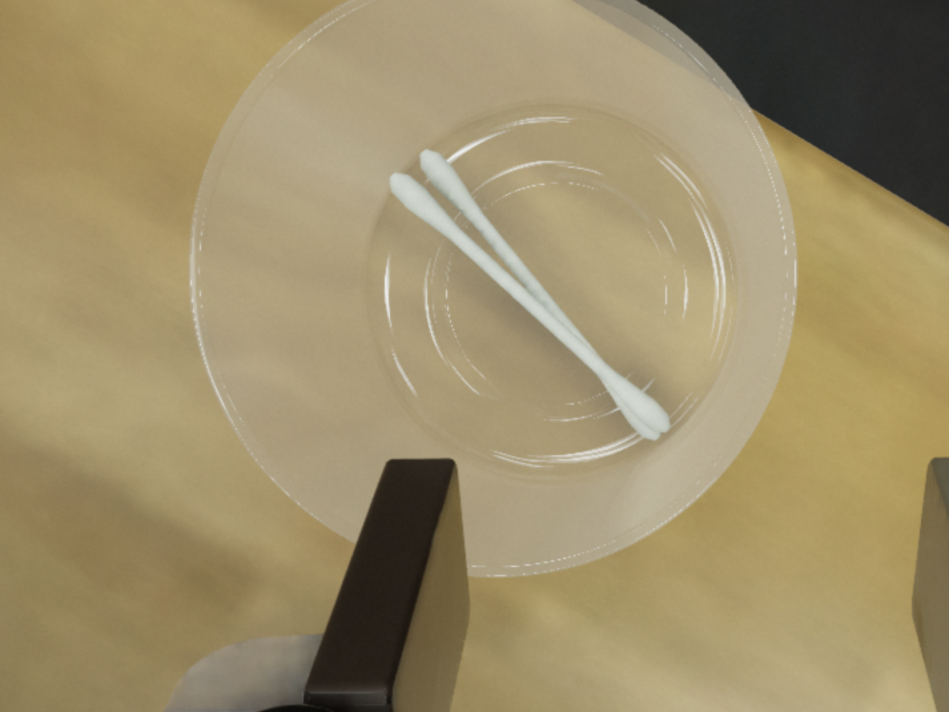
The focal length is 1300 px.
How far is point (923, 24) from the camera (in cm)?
100.7
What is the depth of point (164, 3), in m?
0.282
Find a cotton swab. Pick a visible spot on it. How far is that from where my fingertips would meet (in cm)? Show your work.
Where the fingertips would meet: at (691, 533), depth ≈ 14.3 cm
Cotton swab: at (433, 213), depth ≈ 25.9 cm
Ahead = object depth - fingertip depth = 25.9 - 14.3 = 11.6 cm
Right of the fingertips ≈ -4.9 cm
Down from the fingertips ≈ -5.2 cm
Total distance = √(ahead² + right² + down²) = √(11.6² + (-4.9)² + (-5.2)²) = 13.6 cm
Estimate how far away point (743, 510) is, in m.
0.286
